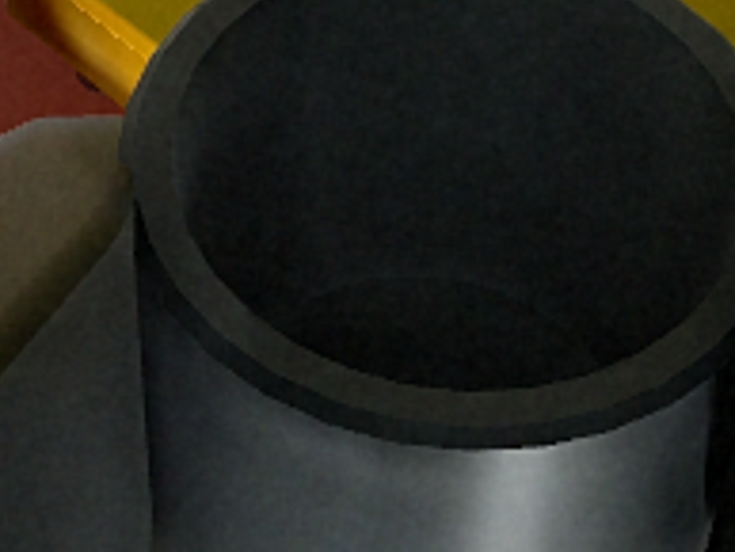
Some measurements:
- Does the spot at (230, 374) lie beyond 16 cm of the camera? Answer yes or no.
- No
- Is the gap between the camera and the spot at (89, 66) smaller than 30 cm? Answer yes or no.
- Yes
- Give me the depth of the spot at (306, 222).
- 9.1 cm
